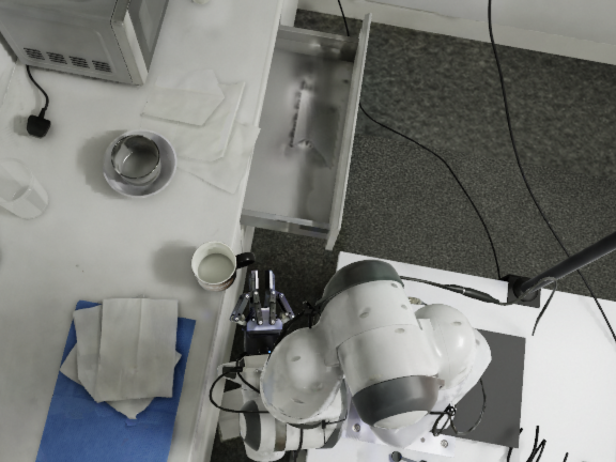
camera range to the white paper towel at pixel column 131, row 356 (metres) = 1.23
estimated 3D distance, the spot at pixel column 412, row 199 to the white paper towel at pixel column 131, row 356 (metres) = 1.41
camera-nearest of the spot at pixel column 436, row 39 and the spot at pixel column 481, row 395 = spot at pixel column 481, row 395
